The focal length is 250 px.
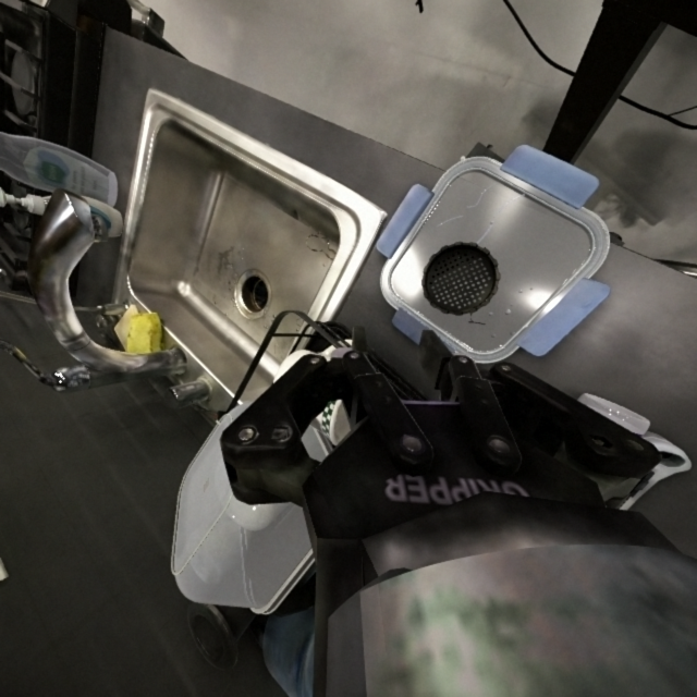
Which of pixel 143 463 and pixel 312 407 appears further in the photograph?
pixel 143 463

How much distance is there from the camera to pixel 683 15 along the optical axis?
0.623 feet

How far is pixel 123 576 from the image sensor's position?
1.106 ft

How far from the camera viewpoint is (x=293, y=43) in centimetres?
125.0

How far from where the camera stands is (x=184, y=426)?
558 mm

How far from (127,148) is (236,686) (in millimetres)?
909

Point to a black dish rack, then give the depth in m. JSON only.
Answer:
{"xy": [256, 359], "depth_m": 0.274}

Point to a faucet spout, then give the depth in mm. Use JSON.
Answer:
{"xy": [62, 235], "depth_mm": 283}

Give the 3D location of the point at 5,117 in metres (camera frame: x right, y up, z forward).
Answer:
(-0.860, 0.581, 0.640)

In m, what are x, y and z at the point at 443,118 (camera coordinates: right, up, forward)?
(0.379, 0.916, 1.013)

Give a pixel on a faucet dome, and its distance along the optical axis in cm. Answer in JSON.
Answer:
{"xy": [60, 381], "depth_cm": 37.7}

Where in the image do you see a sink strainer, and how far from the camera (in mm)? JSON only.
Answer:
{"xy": [448, 258], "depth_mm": 275}

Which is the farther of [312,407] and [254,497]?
[312,407]

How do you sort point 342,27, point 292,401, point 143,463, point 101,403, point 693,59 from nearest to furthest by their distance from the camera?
point 292,401, point 143,463, point 101,403, point 693,59, point 342,27

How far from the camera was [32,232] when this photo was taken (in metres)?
0.595

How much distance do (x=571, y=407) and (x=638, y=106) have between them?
75.6cm

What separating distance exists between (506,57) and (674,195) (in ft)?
2.378

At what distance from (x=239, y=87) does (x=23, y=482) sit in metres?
0.659

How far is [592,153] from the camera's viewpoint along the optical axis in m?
0.840

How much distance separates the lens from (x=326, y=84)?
1.205 metres

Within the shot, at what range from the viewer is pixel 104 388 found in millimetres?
541
